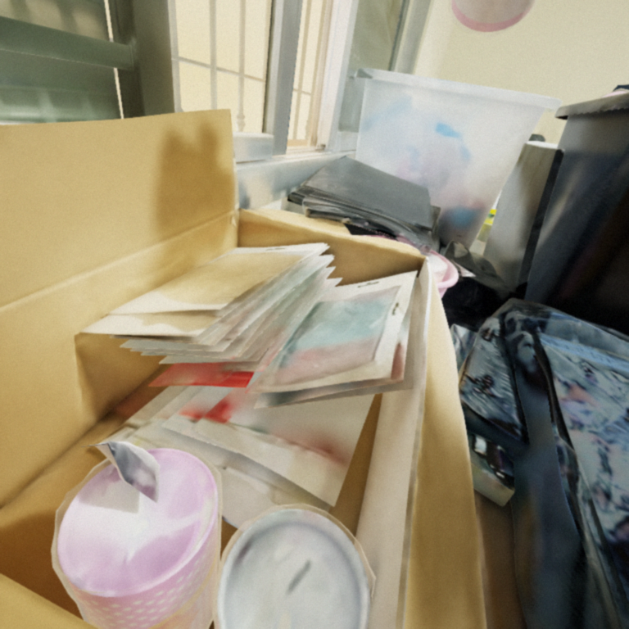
Where along the depth axis is the black plastic bag at (x=402, y=206), counting from the camera?
609mm.

Tell me how far into the scene the upright thin panel at (x=513, y=211) sits, measured from the camera.
711mm.

How much larger is the depth of the surface at (x=408, y=210) than that of the surface at (x=322, y=235)?
167mm.

what is distance of the flat rectangular packet at (x=286, y=373) to the camera
276mm.

what depth is the surface at (x=580, y=298) at
481mm.

Is the surface at (x=71, y=265) farther from the camera than the surface at (x=90, y=572)? (Y/N)
Y.

The surface at (x=322, y=236) — depth?
432mm.

How far is the upright thin panel at (x=513, y=211) located from the black plastic bag at (x=402, y=206)?
282mm.

